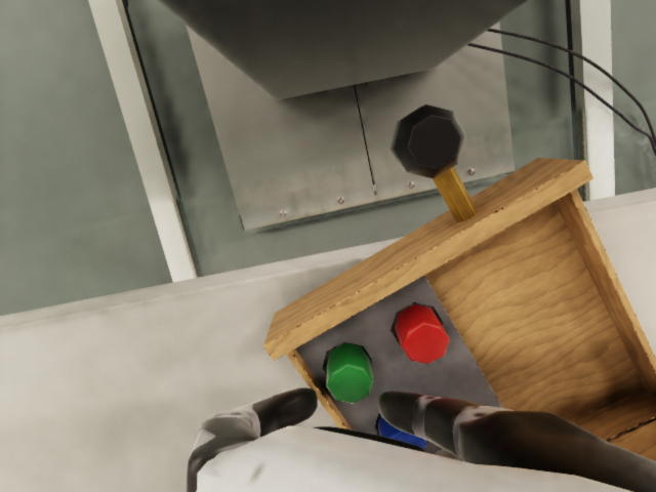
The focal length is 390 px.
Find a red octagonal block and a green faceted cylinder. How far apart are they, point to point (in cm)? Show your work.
Red octagonal block: pixel (416, 334), depth ≈ 15.4 cm
Green faceted cylinder: pixel (357, 374), depth ≈ 15.8 cm
Gap in the image plane ≈ 2.9 cm
Depth gap = 15.8 − 15.4 = 0.4 cm
Total distance = √(gap in the image plane² + depth gap²) = √(2.9² + 0.4²) = 2.9 cm
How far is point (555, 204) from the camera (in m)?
0.166
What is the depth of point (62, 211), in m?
1.041
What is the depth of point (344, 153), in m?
0.941
